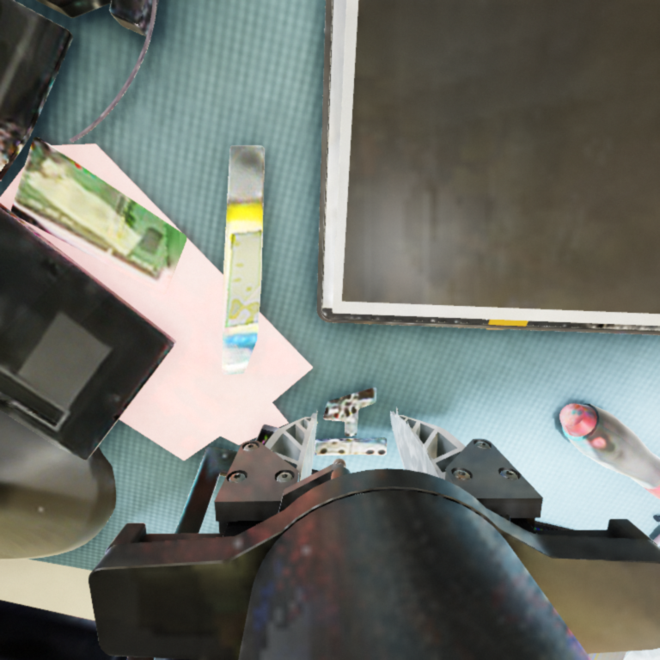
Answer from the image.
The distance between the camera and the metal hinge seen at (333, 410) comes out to 0.19 m.
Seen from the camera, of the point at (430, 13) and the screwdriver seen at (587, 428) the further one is the screwdriver seen at (587, 428).
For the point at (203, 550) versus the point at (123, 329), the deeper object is the point at (123, 329).
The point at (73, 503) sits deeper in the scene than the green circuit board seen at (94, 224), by 0.06 m.
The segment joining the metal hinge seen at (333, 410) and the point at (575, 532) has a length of 0.12 m.
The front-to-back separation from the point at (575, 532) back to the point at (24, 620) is 0.05 m.
